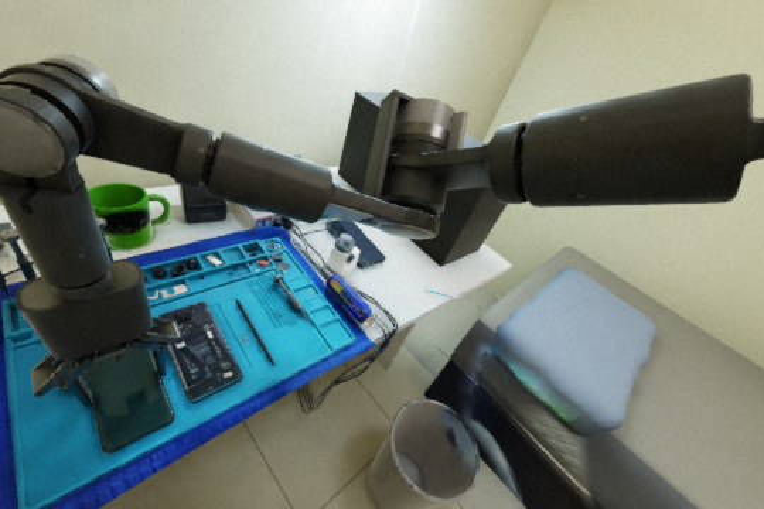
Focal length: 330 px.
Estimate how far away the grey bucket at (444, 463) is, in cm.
97.0
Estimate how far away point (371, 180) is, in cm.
35.9
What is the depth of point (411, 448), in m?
1.17
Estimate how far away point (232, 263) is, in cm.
63.0
